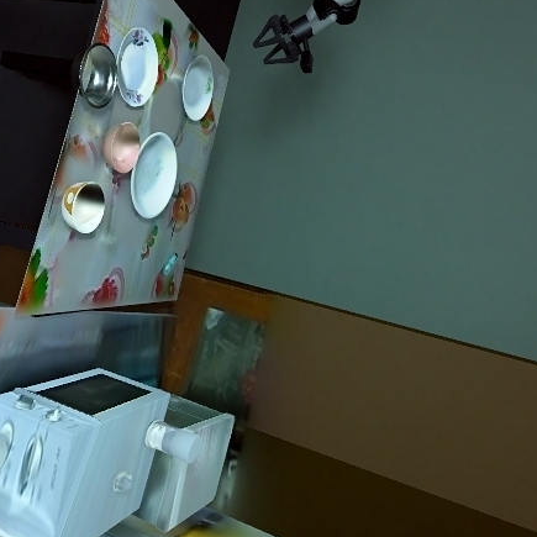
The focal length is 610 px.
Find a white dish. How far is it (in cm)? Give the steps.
Pixel: (158, 152)
Edge pixels: (153, 133), (153, 216)
Size in the image = 216 - 133 = 83 px
Actual size: about 20.8 cm
Depth = focal length * actual size / size in the image = 610 * 20.8 / 83 = 152.9 cm
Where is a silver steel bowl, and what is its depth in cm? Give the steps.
Pixel: (100, 68)
Edge pixels: (77, 54), (114, 91)
Size in the image = sqrt((114 - 77)^2 + (91 - 54)^2) = 52 px
Actual size: about 10.9 cm
Depth = focal length * actual size / size in the image = 610 * 10.9 / 52 = 127.9 cm
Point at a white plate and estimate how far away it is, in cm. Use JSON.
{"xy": [143, 51], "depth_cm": 136.9}
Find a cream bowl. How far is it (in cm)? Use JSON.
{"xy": [82, 195], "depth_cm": 130.6}
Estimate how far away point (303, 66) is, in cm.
152.0
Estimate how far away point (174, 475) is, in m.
1.546
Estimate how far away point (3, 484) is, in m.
1.204
